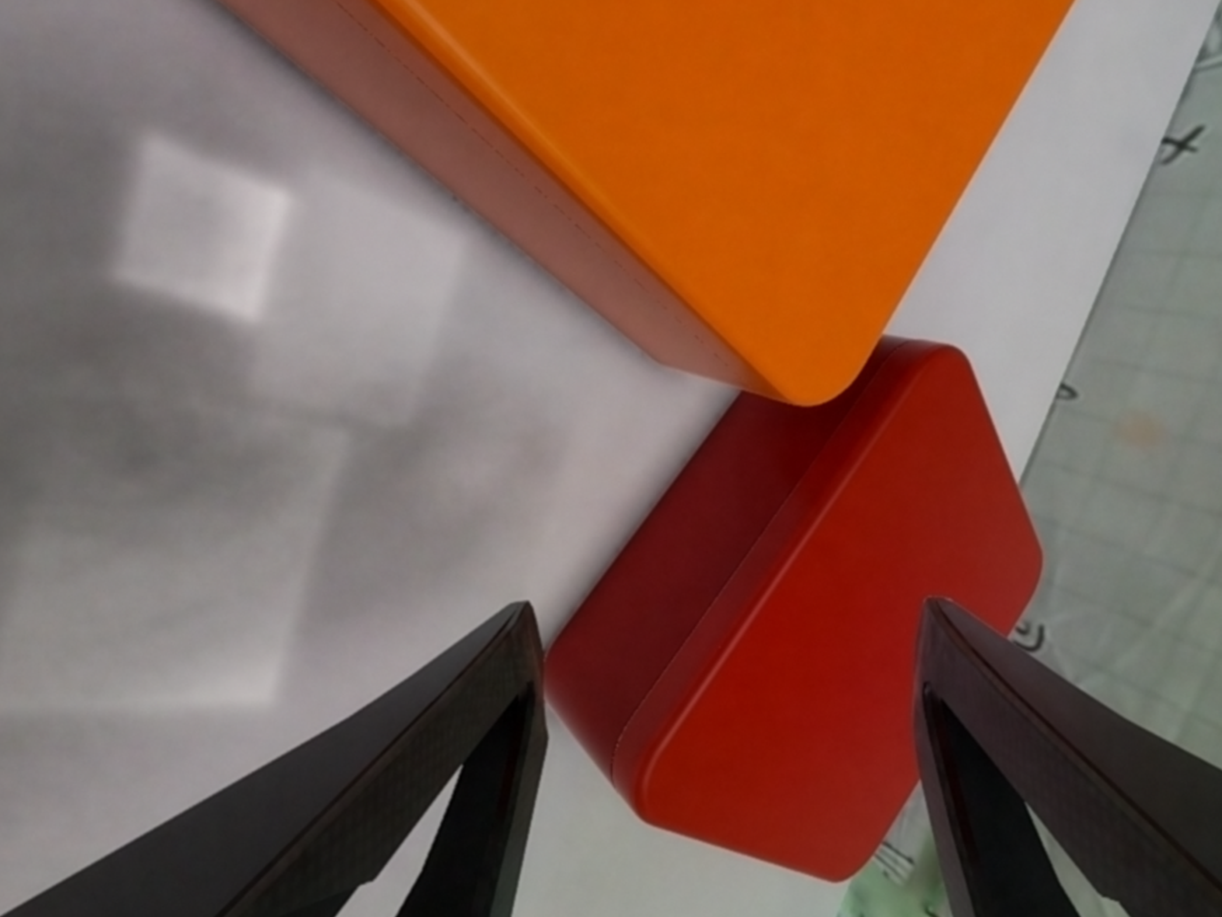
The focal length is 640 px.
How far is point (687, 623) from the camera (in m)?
0.20
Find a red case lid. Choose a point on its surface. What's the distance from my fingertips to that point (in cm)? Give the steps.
Where the fingertips would meet: pixel (721, 637), depth ≈ 9.9 cm
Red case lid: pixel (845, 557), depth ≈ 20.6 cm
Ahead = object depth - fingertip depth = 20.6 - 9.9 = 10.7 cm
Right of the fingertips ≈ 4.6 cm
Down from the fingertips ≈ 0.1 cm
Distance = √(ahead² + right² + down²) = √(10.7² + 4.6² + 0.1²) = 11.6 cm
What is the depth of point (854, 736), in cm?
24.6
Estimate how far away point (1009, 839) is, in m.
0.08
